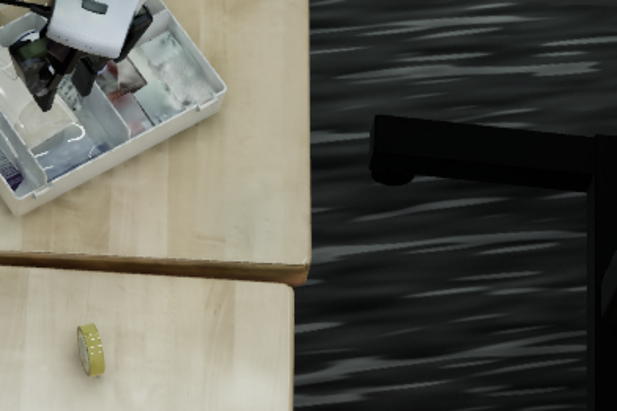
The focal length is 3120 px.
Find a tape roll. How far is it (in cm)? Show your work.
Pixel: (88, 342)
Endpoints: (85, 324), (95, 375)
Apparent size = sqrt((95 - 85)**2 + (375 - 324)**2) = 52 px
Actual size ~ 4.5 cm
Depth = focal length * actual size / apparent size = 3120 * 4.5 / 52 = 270.0 cm
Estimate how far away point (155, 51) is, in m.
2.881
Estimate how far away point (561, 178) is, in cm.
386.8
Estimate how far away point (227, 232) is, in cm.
281.8
